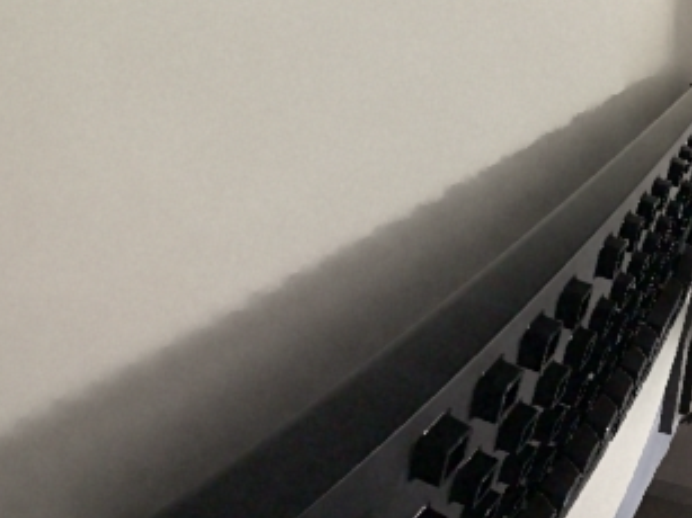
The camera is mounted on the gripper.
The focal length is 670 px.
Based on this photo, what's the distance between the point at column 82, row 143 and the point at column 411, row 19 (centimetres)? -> A straight line from the point at column 82, row 143 to the point at column 411, row 19 would be 8.0 cm long.
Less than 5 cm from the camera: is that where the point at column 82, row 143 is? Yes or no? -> no
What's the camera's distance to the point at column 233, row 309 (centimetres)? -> The point at column 233, row 309 sits 10.7 cm from the camera.
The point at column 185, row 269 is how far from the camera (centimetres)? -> Relative to the camera, the point at column 185, row 269 sits at a depth of 9.8 cm.
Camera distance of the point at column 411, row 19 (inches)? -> From the lens, the point at column 411, row 19 is about 5.3 in away.
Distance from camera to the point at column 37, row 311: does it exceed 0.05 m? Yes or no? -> yes
